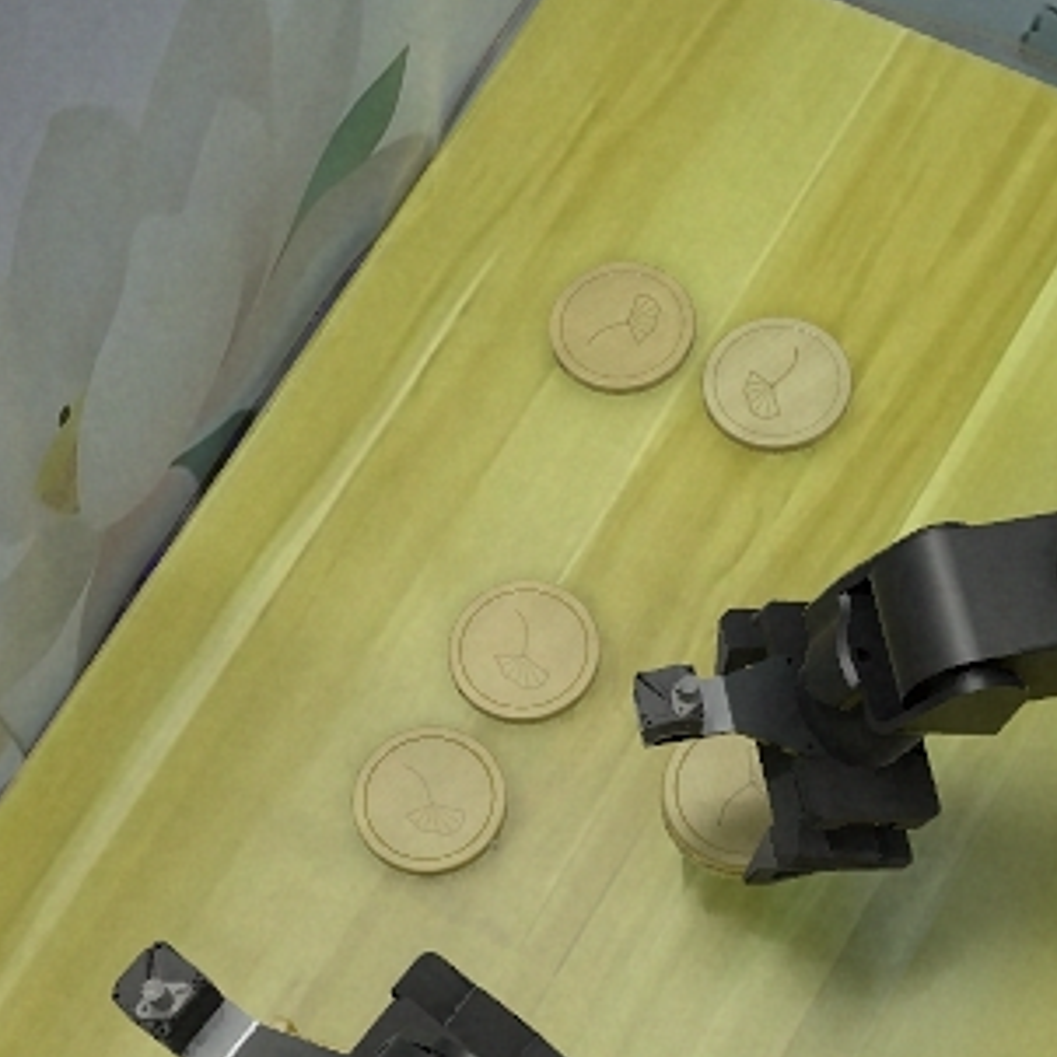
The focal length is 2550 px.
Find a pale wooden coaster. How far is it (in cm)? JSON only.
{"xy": [768, 407], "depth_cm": 131.2}
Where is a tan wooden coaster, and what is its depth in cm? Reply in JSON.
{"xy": [523, 677], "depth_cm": 127.5}
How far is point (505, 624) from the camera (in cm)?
128.7
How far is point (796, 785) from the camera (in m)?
1.077
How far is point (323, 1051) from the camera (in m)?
0.840
